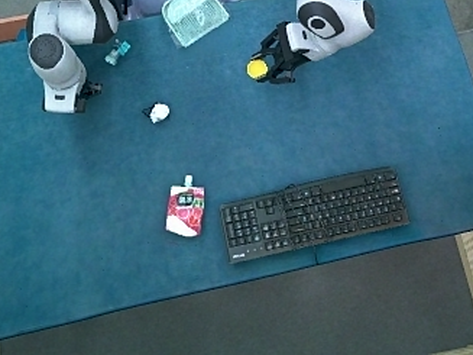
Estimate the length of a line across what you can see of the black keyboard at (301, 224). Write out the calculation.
Real span ~ 43.8 cm
Opposite edges: (225, 240), (404, 204)
Span in the image = sqrt((404 - 225)**2 + (240 - 204)**2) = 183 px
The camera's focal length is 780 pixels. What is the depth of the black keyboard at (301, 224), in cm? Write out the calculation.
Depth = focal length * real span / span in the image = 780 * 43.8 / 183 = 186.7 cm
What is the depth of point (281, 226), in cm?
185.3
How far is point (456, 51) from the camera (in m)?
2.039
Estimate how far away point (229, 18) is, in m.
2.027
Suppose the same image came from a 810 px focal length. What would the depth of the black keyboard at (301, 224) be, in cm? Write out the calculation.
Depth = focal length * real span / span in the image = 810 * 43.8 / 183 = 193.9 cm
